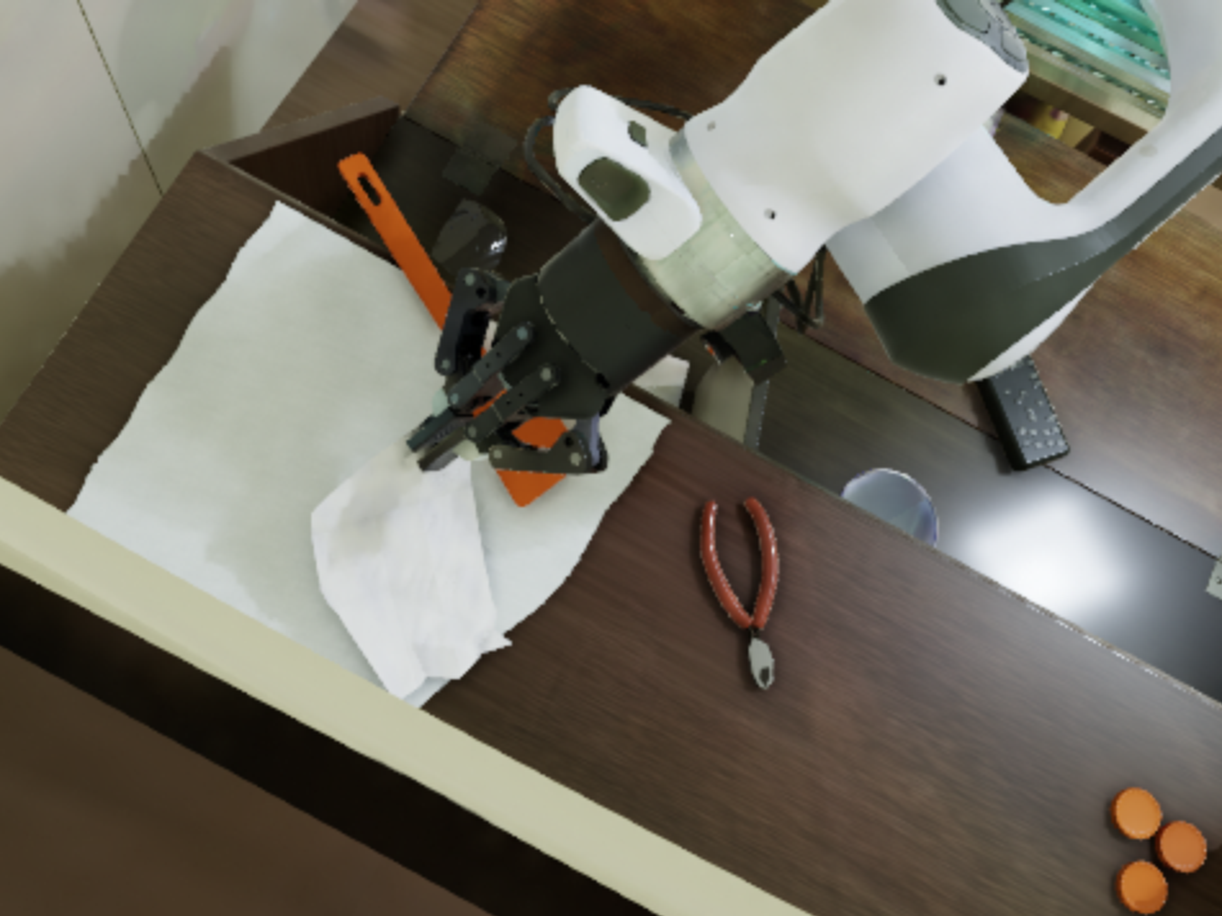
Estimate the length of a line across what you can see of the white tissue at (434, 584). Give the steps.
True span ≈ 14.1 cm
Endpoints: (356, 471), (482, 653)
Apparent span = √((482 - 356)² + (653 - 471)²) = 221 px
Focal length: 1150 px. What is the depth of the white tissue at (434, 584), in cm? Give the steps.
Depth = focal length · true span / apparent span = 1150 · 14.1 / 221 = 73.4 cm
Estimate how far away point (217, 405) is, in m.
0.735
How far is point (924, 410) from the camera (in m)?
1.080
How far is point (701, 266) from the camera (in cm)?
52.5
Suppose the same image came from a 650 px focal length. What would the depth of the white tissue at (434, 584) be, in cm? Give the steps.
Depth = focal length · true span / apparent span = 650 · 14.1 / 221 = 41.5 cm
